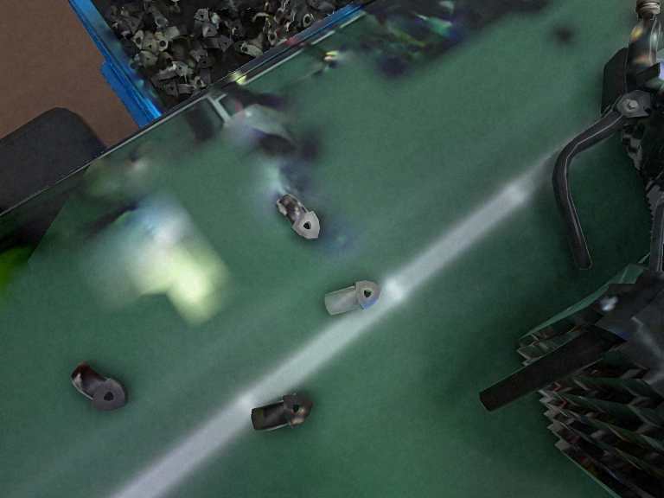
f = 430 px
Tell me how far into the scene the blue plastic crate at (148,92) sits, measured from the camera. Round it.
0.48m
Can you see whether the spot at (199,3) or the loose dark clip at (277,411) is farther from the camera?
the spot at (199,3)
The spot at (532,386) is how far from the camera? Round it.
0.20m
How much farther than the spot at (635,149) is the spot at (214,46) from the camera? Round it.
0.20m
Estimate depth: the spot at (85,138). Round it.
0.83m
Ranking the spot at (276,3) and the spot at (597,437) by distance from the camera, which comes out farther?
the spot at (276,3)
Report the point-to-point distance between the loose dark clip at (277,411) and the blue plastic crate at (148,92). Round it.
0.40m
